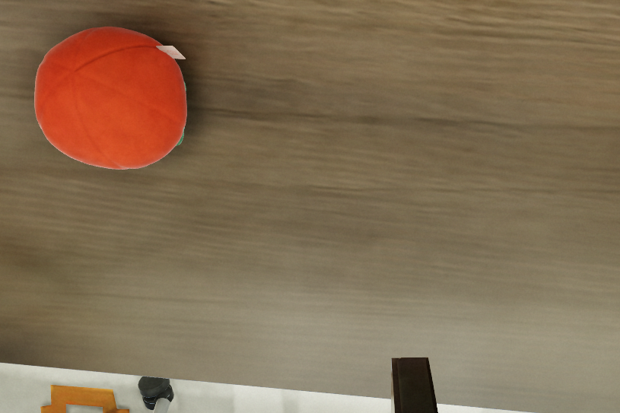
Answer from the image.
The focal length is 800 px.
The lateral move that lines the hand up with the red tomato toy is 124 mm left.
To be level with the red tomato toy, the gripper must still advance 117 mm.
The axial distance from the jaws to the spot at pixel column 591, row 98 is 167 mm.
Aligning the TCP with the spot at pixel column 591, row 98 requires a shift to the right.
